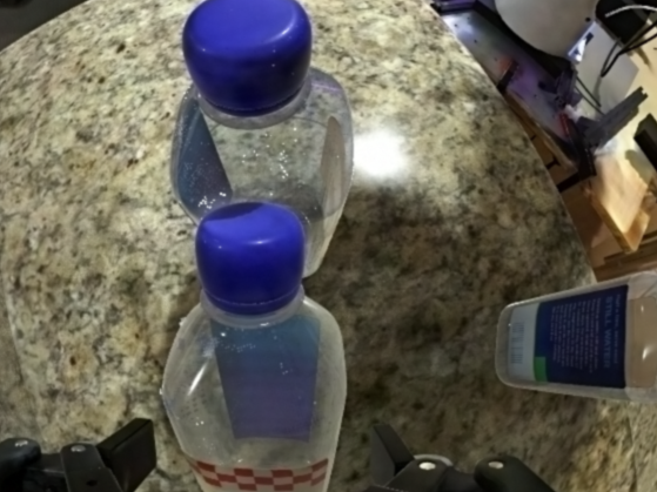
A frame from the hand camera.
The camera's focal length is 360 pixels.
Question: For this image, determine the depth of the point at (518, 238). Measure in centimeters. Format: JSON
Answer: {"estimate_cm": 26.3}

Question: How far is the point at (127, 186) from me, looking through this camera? Measure in centimeters. Format: JSON
Answer: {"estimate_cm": 24.2}

Question: The point at (21, 442) is how far from the point at (269, 222)? Measure in centimeters. Format: JSON
Answer: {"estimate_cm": 9.9}

Question: What's the distance from my viewpoint to the point at (611, 292)? Measure in centimeters. Format: JSON
Answer: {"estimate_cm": 13.7}

Question: Quick check: how far is the point at (525, 415) from the point at (518, 238)? Measure in centimeters. Format: JSON
Answer: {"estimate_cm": 13.6}

Question: Give the depth of the point at (21, 442) relative to the camera. Measure in centimeters. Format: JSON
Answer: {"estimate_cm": 6.6}

Question: I need the actual distance from the point at (229, 274) to the point at (611, 292), not the on-screen one. Measure in centimeters. Format: JSON
Answer: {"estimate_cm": 16.8}

